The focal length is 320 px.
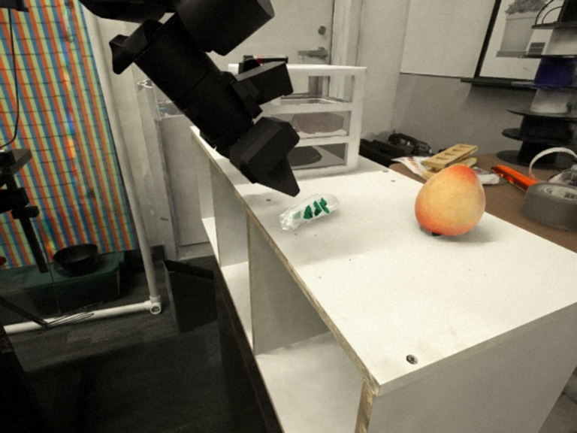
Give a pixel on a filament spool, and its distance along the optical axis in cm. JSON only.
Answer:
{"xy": [557, 74], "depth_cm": 82.1}

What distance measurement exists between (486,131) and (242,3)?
133.9 centimetres

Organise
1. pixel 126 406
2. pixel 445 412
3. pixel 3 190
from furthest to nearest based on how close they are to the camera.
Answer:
pixel 126 406 > pixel 3 190 > pixel 445 412

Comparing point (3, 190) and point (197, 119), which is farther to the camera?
point (3, 190)

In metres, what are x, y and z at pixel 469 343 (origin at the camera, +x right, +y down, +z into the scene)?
(0.132, 0.093, 0.237)

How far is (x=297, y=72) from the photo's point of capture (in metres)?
0.484

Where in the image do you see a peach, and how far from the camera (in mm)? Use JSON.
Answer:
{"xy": [453, 187], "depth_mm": 348}

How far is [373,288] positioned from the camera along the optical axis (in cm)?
29.3

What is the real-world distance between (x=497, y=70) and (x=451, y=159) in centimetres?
68.0

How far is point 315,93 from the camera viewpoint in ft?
2.243

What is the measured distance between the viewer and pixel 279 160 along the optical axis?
0.293 m

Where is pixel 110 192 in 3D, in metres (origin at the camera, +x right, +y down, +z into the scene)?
(-0.761, -0.101, 1.388)

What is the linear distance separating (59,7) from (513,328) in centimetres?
153.0

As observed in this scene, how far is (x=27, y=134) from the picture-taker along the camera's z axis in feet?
3.969

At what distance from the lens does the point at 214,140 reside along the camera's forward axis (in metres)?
0.338

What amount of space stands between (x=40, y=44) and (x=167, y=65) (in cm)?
123.5

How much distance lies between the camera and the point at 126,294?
147.0cm

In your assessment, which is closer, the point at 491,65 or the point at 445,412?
the point at 445,412

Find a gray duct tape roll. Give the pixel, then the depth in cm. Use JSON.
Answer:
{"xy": [548, 201], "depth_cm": 56.2}

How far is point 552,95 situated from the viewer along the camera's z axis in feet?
2.764
